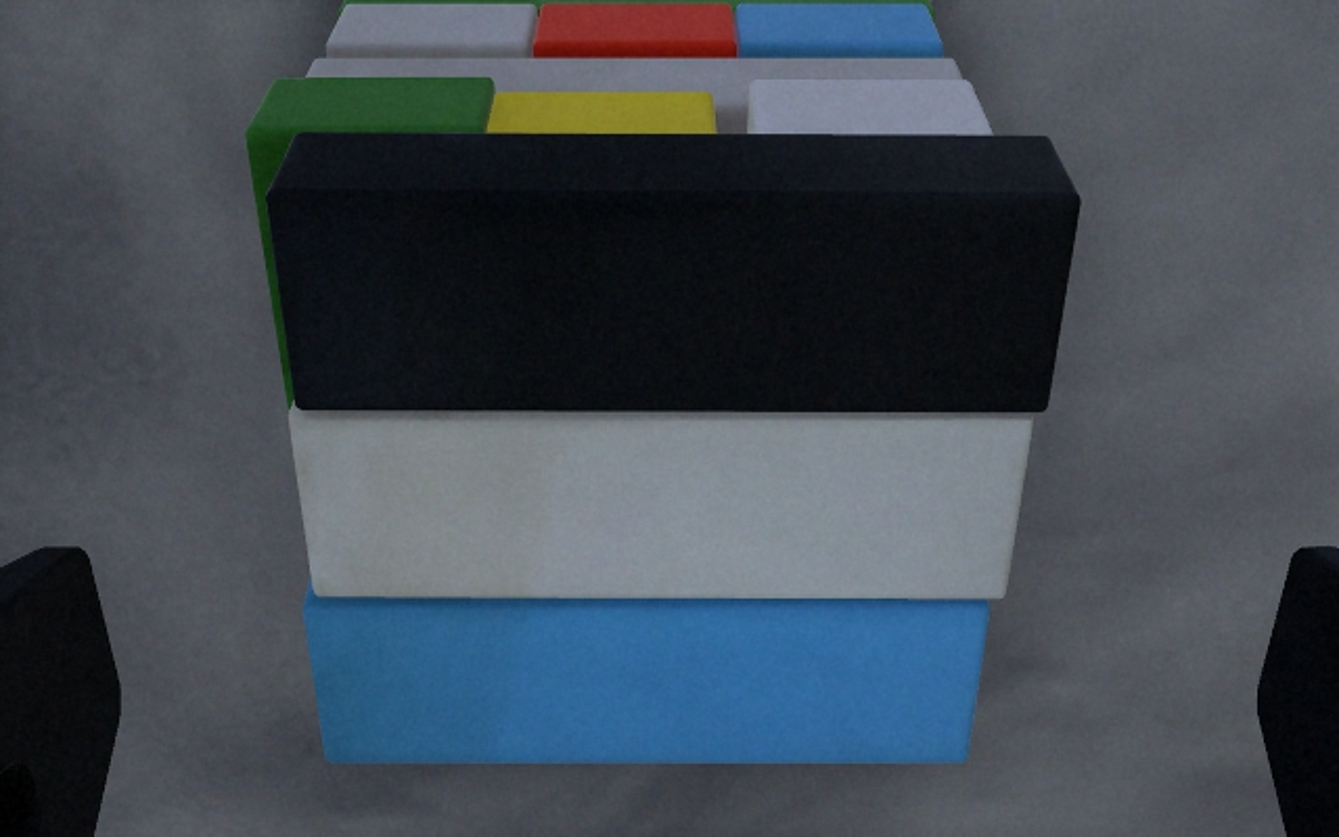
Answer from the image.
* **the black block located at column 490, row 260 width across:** 0.019 m
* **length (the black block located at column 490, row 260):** 0.051 m
